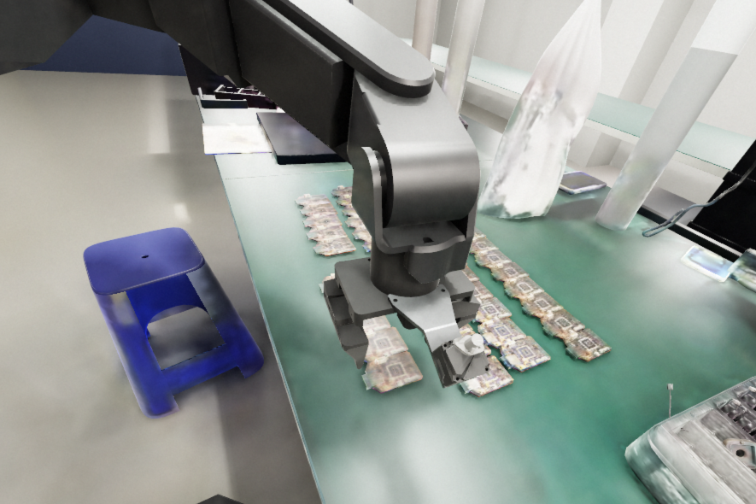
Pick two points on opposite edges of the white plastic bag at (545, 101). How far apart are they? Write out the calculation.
Physical size ≈ 12.1 cm
Edges: (522, 92), (586, 118)
Size in pixels = √((586 - 522)² + (118 - 92)²) = 69 px
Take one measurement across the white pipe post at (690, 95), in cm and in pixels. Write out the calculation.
Physical size ≈ 6.6 cm
Edges: (670, 82), (705, 105)
Size in pixels = √((705 - 670)² + (105 - 82)²) = 42 px
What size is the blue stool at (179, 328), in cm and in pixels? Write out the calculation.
Physical size ≈ 48.4 cm
Edges: (140, 233), (201, 382)
Size in pixels = √((201 - 140)² + (382 - 233)²) = 161 px
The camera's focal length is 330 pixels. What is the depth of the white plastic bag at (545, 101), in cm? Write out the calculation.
Depth = focal length · physical size / size in pixels = 330 · 12.1 / 69 = 57.9 cm
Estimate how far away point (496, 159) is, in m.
0.597
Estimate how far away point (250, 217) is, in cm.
55.6
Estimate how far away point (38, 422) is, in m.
0.976
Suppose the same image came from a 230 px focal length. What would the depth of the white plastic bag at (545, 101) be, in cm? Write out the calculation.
Depth = focal length · physical size / size in pixels = 230 · 12.1 / 69 = 40.3 cm
